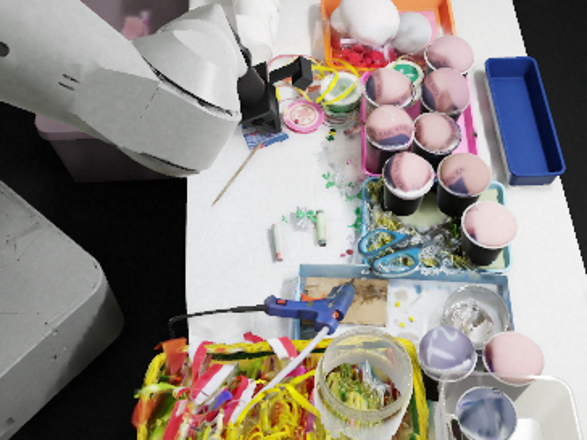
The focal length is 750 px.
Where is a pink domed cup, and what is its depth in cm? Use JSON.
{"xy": [376, 128], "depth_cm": 112.0}
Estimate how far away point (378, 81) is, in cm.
116.3
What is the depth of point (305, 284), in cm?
112.4
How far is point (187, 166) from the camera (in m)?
0.65
